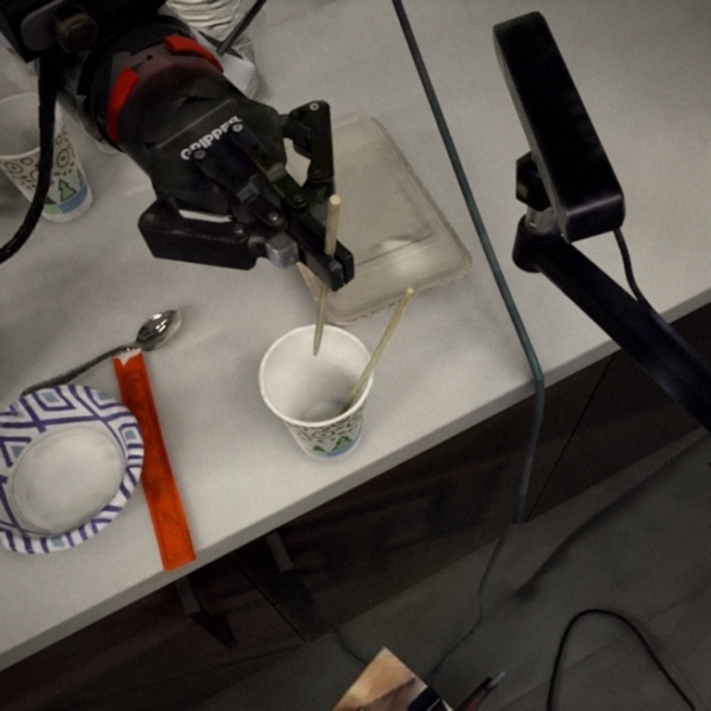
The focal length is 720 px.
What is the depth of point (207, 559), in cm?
63.7
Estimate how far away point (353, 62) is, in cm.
89.3
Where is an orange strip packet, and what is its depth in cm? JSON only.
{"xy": [125, 367], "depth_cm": 69.6}
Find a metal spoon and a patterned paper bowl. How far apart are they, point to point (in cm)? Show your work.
Metal spoon: at (155, 338), depth: about 71.5 cm
Patterned paper bowl: at (45, 487), depth: about 64.0 cm
Gap in the image plane: about 15.4 cm
Depth gap = 71.5 - 64.0 = 7.5 cm
Distance = sqrt(gap in the image plane^2 + depth gap^2) = sqrt(15.4^2 + 7.5^2) = 17.1 cm
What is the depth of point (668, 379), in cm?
45.0
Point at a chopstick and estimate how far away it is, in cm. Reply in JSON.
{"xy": [330, 249], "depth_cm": 35.4}
